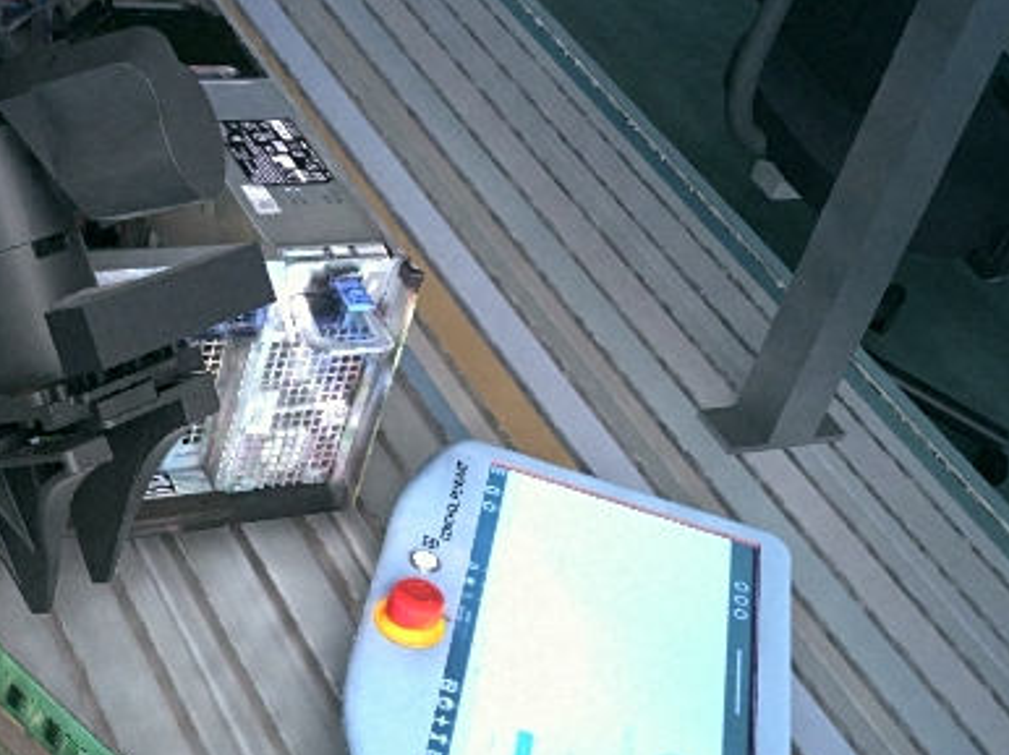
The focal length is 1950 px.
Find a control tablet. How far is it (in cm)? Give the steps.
Pixel: (628, 623)
Edge pixels: (361, 618), (789, 742)
Apparent size = sqrt((789 - 361)^2 + (742 - 618)^2) = 446 px
Actual size: about 23.1 cm
Depth = focal length * actual size / apparent size = 1950 * 23.1 / 446 = 101.0 cm
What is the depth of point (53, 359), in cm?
79.1
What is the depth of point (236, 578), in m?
1.05
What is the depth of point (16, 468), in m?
0.82
